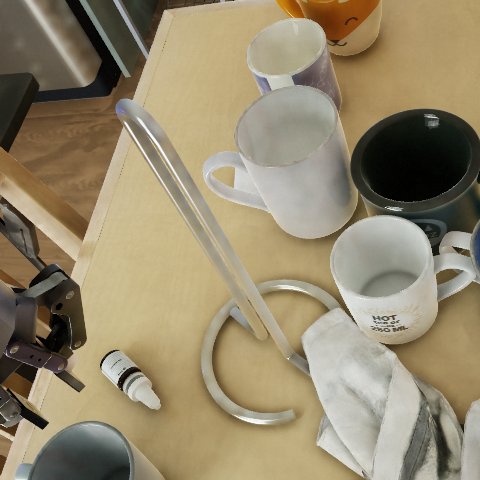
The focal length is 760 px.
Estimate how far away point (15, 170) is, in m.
0.853
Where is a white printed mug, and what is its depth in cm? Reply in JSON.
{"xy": [381, 253], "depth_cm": 63.5}
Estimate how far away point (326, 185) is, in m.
0.637
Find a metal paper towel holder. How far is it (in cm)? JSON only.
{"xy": [133, 112], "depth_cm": 41.3}
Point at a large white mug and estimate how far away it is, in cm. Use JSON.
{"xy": [314, 154], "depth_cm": 60.4}
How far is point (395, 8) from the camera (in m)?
0.839
